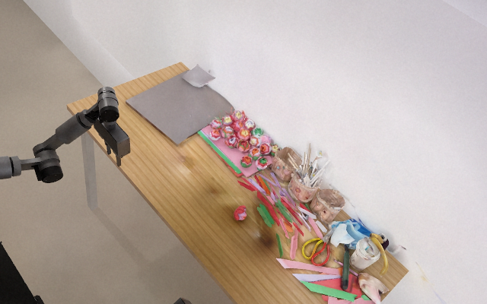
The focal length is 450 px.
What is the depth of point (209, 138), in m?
1.903
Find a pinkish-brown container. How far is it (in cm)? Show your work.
Pixel: (325, 198)
Opposite edges: (317, 215), (337, 192)
Size in pixels = sqrt((337 - 317)^2 + (215 - 192)^2) = 30 px
Real size: about 12.1 cm
Depth = focal length * real size / size in pixels = 450 * 12.1 / 30 = 181.5 cm
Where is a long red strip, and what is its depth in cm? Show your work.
Pixel: (259, 197)
Opposite edges: (257, 190), (279, 223)
Size in pixels = sqrt((279 - 257)^2 + (223 - 190)^2) = 40 px
Real size: about 16.2 cm
Depth = focal length * real size / size in pixels = 450 * 16.2 / 40 = 182.2 cm
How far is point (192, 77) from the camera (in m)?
2.052
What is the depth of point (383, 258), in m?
1.549
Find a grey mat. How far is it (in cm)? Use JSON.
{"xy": [169, 106], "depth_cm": 197.2}
